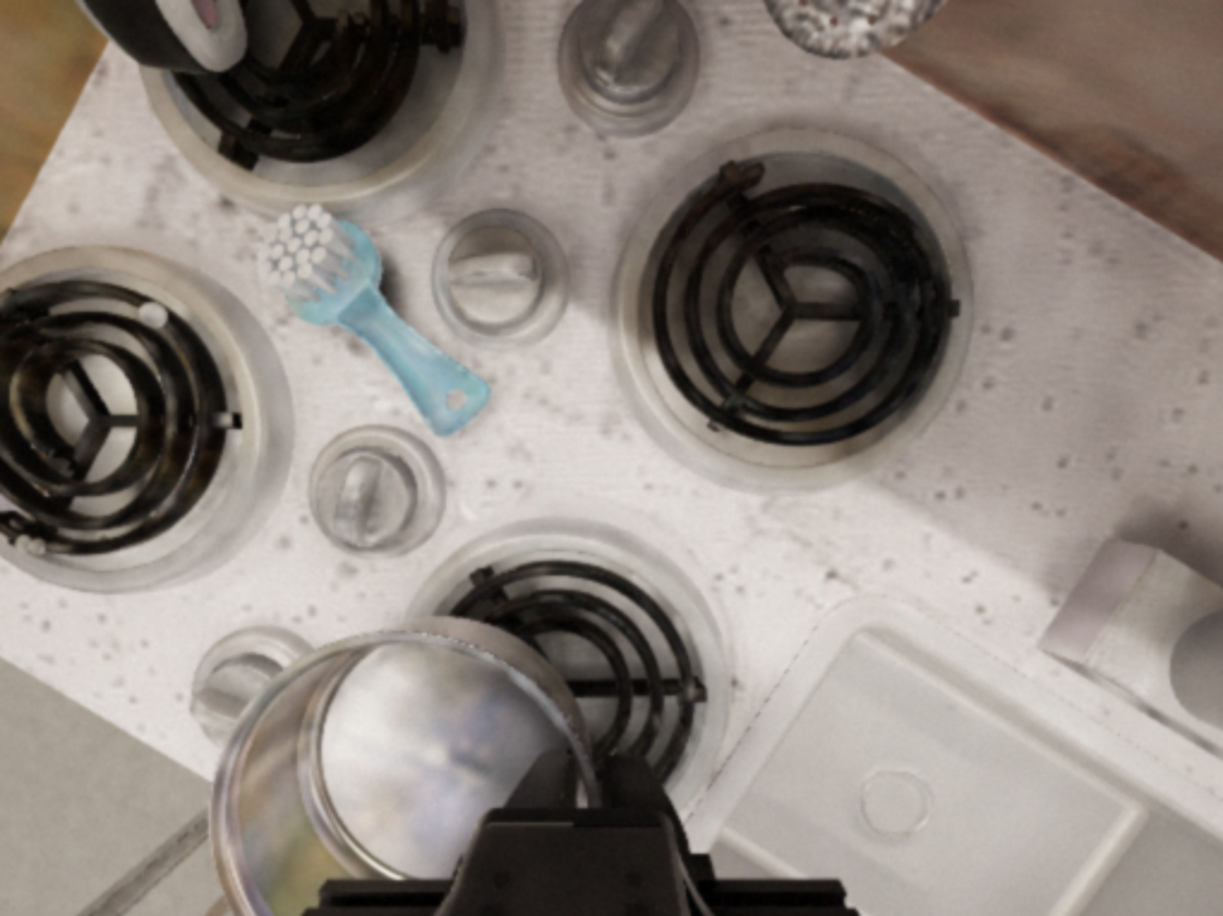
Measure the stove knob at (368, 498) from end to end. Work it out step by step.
True size ≈ 3.7 cm
Opposite edges: (316, 498), (416, 498)
Apparent size = 416 - 316 = 100 px
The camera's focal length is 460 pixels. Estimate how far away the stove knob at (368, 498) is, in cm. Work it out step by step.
Depth = focal length * true size / apparent size = 460 * 3.7 / 100 = 17.0 cm
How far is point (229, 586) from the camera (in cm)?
18.8
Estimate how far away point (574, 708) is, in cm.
12.9
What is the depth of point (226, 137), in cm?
16.4
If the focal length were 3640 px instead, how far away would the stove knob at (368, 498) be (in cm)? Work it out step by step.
Depth = focal length * true size / apparent size = 3640 * 3.7 / 100 = 134.7 cm
